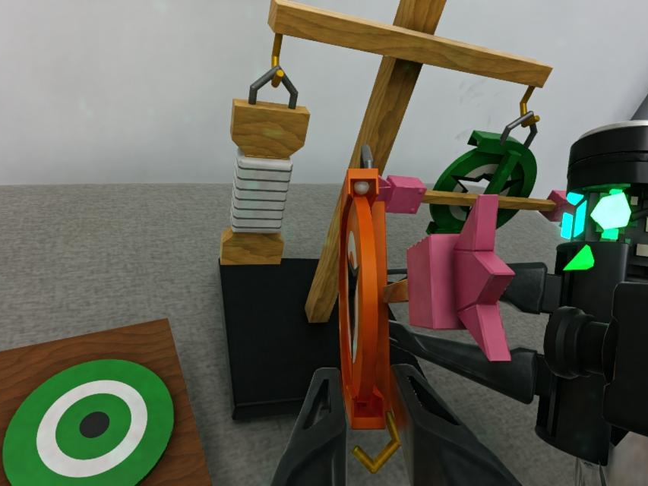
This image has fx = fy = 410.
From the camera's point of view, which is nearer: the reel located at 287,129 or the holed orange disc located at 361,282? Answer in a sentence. Looking at the reel located at 287,129 and the holed orange disc located at 361,282, what sits nearer the lens is the holed orange disc.
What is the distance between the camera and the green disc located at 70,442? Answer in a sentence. The photo places the green disc located at 70,442 at a depth of 0.146m.
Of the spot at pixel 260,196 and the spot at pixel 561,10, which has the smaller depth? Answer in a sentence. In the comparison between the spot at pixel 260,196 and the spot at pixel 561,10, the closer to the camera is the spot at pixel 260,196.
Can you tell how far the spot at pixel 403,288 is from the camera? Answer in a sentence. Looking through the camera, the spot at pixel 403,288 is about 0.097m away.
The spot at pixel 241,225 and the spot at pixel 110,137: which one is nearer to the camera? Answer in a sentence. Looking at the spot at pixel 241,225 and the spot at pixel 110,137, the camera sits closer to the spot at pixel 241,225.
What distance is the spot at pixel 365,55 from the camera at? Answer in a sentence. Measured from the camera, the spot at pixel 365,55 is 0.629m away.
